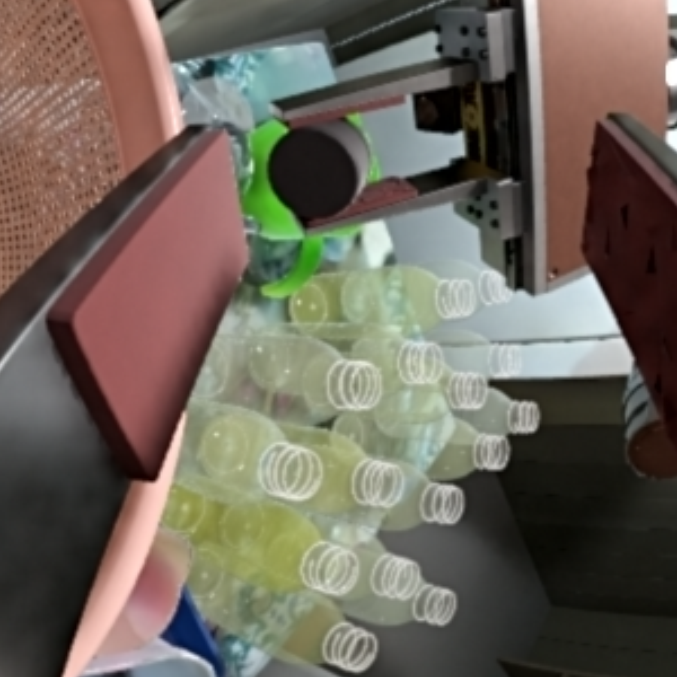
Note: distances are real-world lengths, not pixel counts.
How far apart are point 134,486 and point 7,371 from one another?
177mm

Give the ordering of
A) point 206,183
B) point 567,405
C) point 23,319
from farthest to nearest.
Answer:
point 567,405 > point 206,183 > point 23,319

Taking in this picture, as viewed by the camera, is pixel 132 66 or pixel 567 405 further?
pixel 567 405

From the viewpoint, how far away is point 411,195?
189 mm

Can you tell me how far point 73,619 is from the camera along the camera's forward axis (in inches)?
1.59

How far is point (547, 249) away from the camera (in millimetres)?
210

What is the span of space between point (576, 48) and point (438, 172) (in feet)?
0.241

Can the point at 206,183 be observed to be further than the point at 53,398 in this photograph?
Yes

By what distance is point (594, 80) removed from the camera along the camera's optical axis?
0.579ft

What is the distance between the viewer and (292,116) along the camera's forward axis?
16.0 centimetres

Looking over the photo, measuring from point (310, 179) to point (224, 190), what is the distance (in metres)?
0.103

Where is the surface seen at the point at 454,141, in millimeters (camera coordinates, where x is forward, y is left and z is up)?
(708, -160, 271)

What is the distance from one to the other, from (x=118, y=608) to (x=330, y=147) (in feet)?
0.593

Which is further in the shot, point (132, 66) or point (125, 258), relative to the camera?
point (132, 66)

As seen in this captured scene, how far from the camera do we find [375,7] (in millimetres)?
1276

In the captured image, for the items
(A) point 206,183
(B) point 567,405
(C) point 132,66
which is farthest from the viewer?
(B) point 567,405

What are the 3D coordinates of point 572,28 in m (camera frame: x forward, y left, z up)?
(0.162, -0.084, 0.110)

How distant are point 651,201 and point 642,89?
188 millimetres

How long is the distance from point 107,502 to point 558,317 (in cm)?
78.6

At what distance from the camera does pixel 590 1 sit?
15.8cm

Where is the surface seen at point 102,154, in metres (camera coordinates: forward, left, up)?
(0.222, 0.109, 0.076)

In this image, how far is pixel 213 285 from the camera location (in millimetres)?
69

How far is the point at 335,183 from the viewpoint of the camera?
0.169 m
